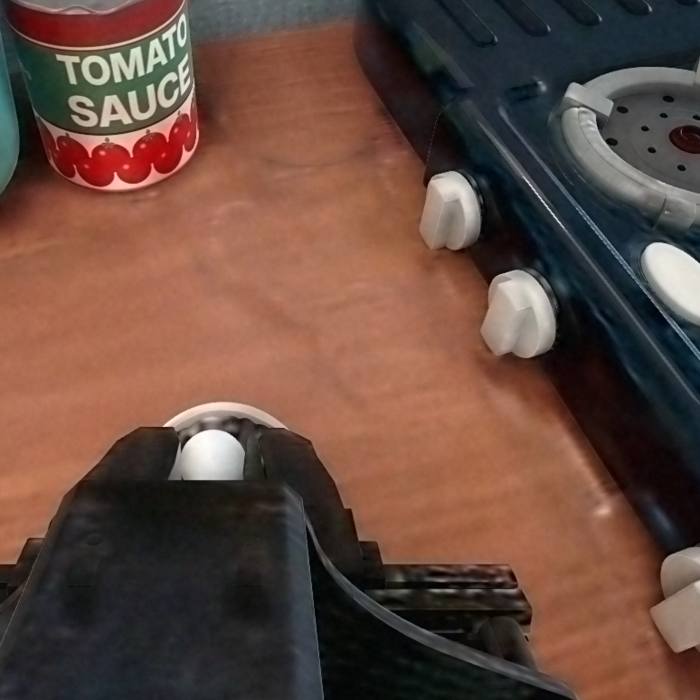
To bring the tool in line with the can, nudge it left.
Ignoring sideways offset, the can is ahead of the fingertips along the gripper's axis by 12 centimetres.
